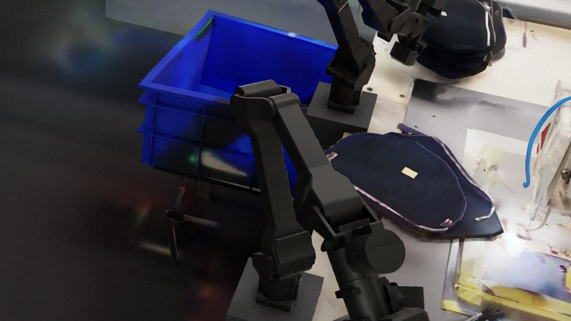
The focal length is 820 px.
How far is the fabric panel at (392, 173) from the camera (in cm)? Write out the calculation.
Real size: about 31.0 cm
Endpoints: (340, 139), (461, 219)
Size in the image = sqrt((461 - 340)^2 + (219 - 139)^2) = 145 px
Distance = focal length * real size / size in the image = 820 * 31.0 / 145 = 175.3 cm
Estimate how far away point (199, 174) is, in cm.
234.0
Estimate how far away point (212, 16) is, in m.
2.530
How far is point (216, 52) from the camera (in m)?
2.602
